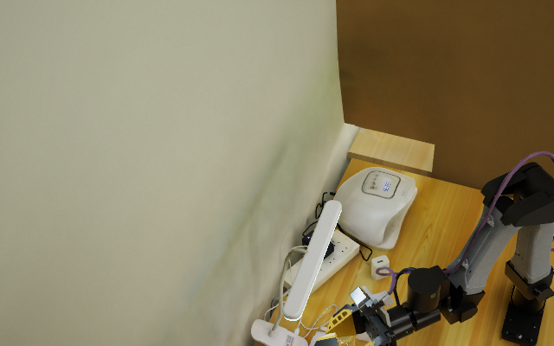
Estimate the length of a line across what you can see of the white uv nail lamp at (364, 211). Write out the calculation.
True size ≈ 18.2 cm
Endpoints: (354, 236), (384, 167)
Size in the image = √((384 − 354)² + (236 − 167)²) = 75 px
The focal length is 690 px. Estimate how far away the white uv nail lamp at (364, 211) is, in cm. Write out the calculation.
Distance = focal length × true size / size in the image = 690 × 18.2 / 75 = 167.4 cm
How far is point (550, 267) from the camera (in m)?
1.32
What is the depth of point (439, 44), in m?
1.48
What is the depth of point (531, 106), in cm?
149.0
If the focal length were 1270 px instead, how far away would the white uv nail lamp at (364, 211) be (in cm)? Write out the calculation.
Distance = focal length × true size / size in the image = 1270 × 18.2 / 75 = 308.2 cm
